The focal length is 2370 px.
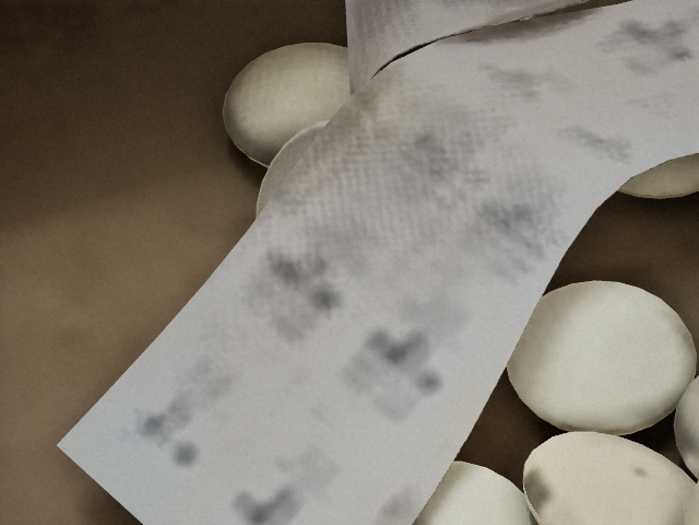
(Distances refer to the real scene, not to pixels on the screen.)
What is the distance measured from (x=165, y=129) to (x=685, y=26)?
143 mm

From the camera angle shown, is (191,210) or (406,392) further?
(191,210)

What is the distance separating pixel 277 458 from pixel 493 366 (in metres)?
0.053

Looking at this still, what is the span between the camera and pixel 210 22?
2.174ft

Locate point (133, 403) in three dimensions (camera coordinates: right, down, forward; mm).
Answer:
(-50, 32, 549)

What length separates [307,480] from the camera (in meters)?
0.529

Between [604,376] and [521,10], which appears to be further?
[521,10]

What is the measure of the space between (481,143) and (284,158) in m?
0.054

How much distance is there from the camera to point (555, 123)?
580 mm

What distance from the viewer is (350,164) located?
575mm

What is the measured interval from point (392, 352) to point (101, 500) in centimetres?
8.0

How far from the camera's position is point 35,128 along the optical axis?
64.0 centimetres

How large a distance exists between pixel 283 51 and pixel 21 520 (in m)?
0.150

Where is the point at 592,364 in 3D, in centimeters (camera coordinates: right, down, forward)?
(5.7, 2.4, 55.6)

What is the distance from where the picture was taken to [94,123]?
0.640 m

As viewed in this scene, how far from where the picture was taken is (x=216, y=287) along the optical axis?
55.9cm

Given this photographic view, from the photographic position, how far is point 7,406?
58.1 cm

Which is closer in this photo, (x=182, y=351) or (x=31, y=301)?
(x=182, y=351)

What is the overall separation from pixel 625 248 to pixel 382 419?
100 mm

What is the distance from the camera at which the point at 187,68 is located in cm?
65.2

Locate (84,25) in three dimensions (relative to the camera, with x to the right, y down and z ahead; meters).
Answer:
(-0.074, -0.066, 0.665)
